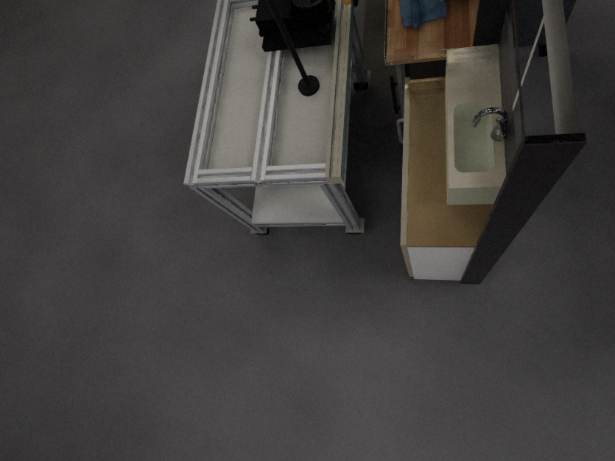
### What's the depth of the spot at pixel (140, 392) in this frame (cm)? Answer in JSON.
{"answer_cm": 143.2}

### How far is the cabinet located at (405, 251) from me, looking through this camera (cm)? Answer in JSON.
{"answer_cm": 92.0}

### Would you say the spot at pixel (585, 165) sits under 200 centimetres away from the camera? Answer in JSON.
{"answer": true}

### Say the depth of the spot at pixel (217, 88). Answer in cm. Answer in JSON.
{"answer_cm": 111.4}

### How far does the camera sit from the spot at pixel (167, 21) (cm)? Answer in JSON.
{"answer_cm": 198.5}

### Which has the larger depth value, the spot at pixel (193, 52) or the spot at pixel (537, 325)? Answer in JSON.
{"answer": "spot at pixel (193, 52)"}

